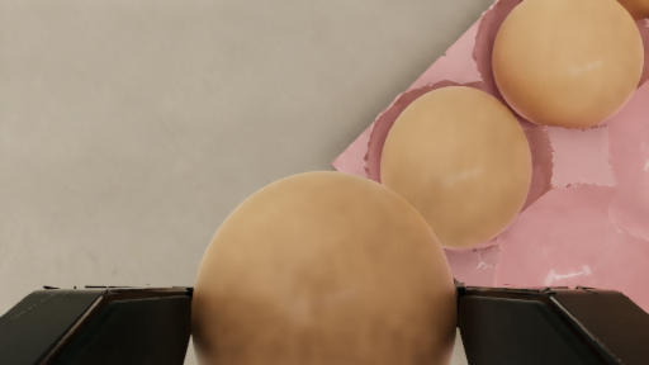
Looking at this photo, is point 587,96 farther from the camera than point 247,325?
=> Yes
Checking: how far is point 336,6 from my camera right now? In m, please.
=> Point 336,6 sits 0.201 m from the camera.
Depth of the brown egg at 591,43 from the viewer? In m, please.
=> The estimated depth of the brown egg at 591,43 from the camera is 0.140 m.
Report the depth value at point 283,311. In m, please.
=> Point 283,311 appears at a camera distance of 0.065 m.
